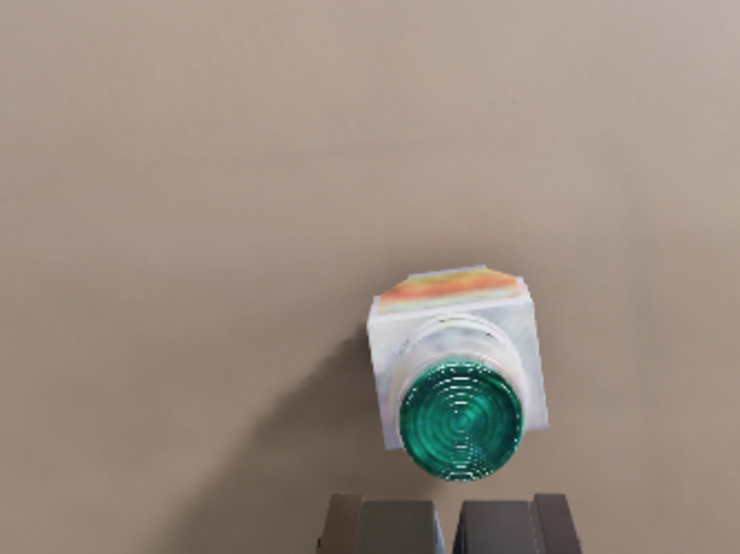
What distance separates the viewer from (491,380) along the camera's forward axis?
9.13 inches

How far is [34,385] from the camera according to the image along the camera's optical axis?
32.3cm

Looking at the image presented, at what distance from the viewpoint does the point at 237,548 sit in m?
0.329

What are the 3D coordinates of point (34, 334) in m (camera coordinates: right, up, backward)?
(-0.087, -0.015, -0.320)

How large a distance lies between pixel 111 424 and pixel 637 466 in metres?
0.138

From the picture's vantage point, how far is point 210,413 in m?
0.322

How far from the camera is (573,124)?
0.991 feet

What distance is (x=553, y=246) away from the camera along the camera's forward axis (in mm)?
309

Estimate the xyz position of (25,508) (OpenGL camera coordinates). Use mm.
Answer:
(-91, -61, -330)

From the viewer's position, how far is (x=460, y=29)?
0.981 ft

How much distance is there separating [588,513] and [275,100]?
0.136m

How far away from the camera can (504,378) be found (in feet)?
0.763

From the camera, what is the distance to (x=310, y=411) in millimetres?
321

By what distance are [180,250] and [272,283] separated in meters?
0.025

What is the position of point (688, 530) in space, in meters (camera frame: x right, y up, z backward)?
(0.084, -0.067, -0.322)
